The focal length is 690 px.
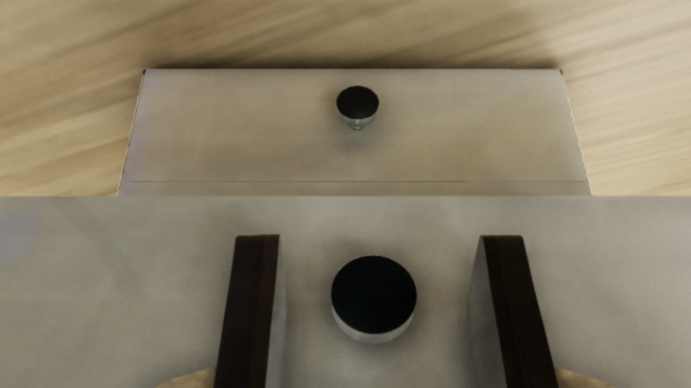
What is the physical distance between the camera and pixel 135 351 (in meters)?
0.12

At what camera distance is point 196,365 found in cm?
12.4

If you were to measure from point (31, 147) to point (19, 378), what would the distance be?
0.21 metres

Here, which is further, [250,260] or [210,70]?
[210,70]

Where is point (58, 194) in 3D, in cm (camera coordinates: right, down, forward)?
(-14.0, 0.0, 33.7)

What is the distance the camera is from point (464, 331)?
0.13 metres

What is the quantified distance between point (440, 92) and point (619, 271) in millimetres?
133

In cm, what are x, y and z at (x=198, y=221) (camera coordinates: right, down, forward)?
(-3.0, 0.6, 14.1)

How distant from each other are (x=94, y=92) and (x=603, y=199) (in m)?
0.21

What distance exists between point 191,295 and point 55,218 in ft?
0.11

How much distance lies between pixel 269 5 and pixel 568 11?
105mm

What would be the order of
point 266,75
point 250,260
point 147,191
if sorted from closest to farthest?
point 250,260 < point 147,191 < point 266,75

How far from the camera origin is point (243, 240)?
4.46 inches

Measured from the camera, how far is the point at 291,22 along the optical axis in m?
0.25

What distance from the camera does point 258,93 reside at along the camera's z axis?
25.5 cm

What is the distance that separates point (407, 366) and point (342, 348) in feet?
0.04

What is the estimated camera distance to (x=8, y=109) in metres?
0.29

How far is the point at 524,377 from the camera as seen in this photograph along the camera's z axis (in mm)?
96

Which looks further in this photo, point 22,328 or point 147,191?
point 147,191

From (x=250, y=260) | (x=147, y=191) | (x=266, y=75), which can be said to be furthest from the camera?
(x=266, y=75)

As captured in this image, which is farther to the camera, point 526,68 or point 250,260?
point 526,68

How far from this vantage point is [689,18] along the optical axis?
248mm

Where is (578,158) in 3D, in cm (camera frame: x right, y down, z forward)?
(8.1, -1.2, 23.9)
